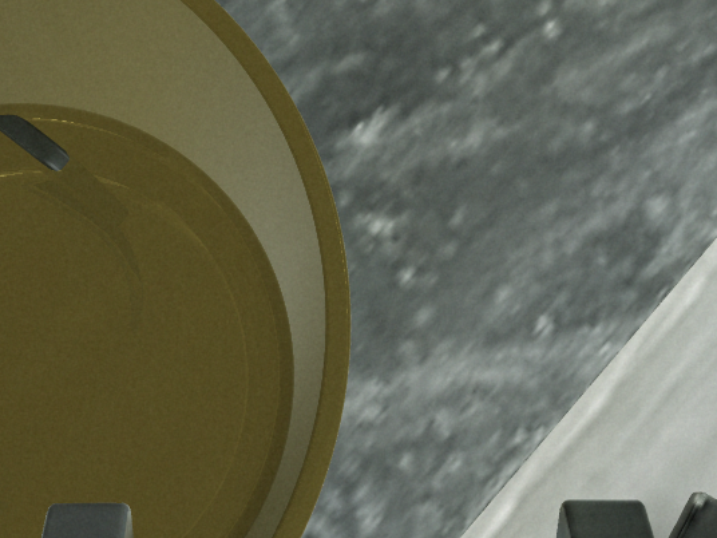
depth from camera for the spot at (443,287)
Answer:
Looks like 0.257 metres.
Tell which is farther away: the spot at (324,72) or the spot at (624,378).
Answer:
It would be the spot at (624,378).
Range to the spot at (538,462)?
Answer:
The spot at (538,462) sits about 1.115 metres away.
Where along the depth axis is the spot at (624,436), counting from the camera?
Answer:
The camera is 1.122 metres from the spot at (624,436).
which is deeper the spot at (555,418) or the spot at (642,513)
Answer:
The spot at (555,418) is more distant.
